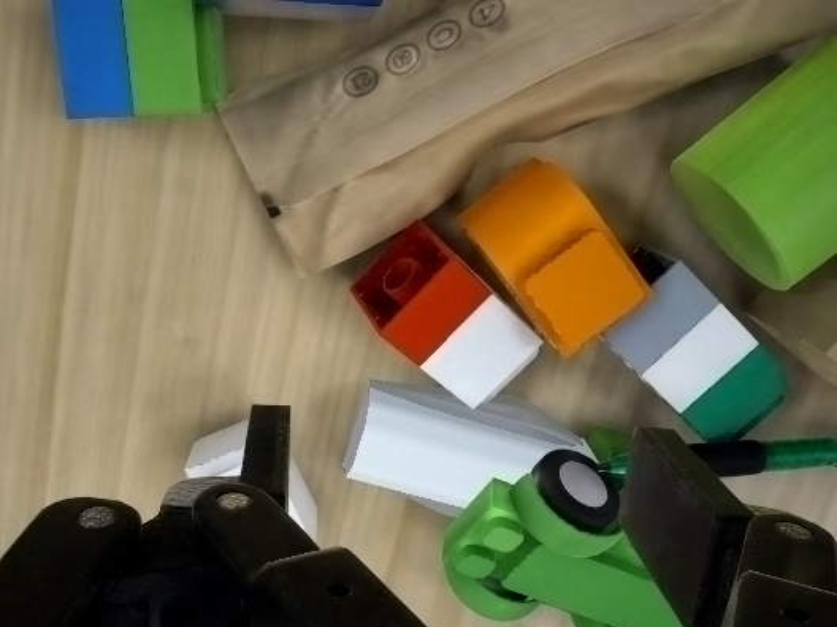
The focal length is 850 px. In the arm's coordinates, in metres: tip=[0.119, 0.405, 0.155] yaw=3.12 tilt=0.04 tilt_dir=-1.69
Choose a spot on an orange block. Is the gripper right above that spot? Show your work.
Orange block: at (563, 225)
Where the gripper would land: (413, 333)
Gap right in the image ~ 0.039 m
Gap up in the image ~ 0.035 m
Image right, in the arm's axes = (cos(yaw), sin(yaw)) = (cos(3.12), sin(3.12)) = (-1.000, 0.022)
Image up, in the arm's axes = (-sin(yaw), cos(yaw)) = (-0.022, -1.000)
Move = gap right * image right + gap up * image up = 0.039 * (-1.000, 0.022) + 0.035 * (-0.022, -1.000) = (-0.040, -0.034) m
New position = tip + move = (0.119, 0.405) + (-0.040, -0.034) = (0.079, 0.371) m
Distance to move = sqrt((-0.040)**2 + (-0.034)**2) = 0.052 m
Lined up (within 0.02 m)? 0.052 >= 0.02, so no
